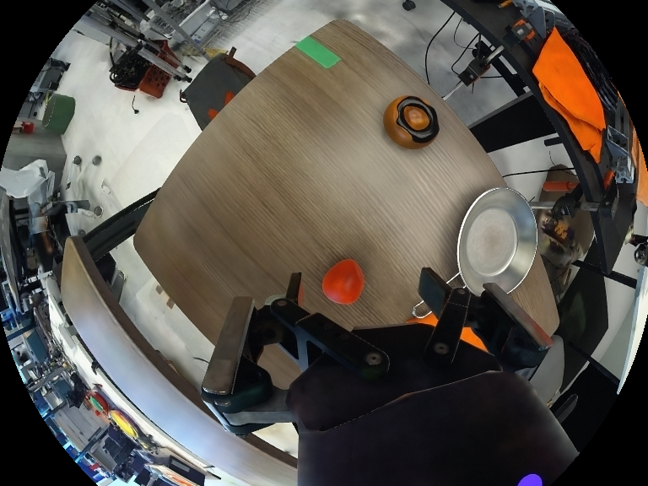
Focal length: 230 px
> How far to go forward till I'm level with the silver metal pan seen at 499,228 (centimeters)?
6.7 cm
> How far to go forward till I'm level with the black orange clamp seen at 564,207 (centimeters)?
6.7 cm
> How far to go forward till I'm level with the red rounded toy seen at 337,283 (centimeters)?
4.3 cm
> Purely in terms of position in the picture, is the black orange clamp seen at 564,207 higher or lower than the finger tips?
higher
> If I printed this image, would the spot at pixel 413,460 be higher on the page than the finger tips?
no
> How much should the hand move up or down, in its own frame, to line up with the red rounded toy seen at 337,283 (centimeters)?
down 2.8 cm
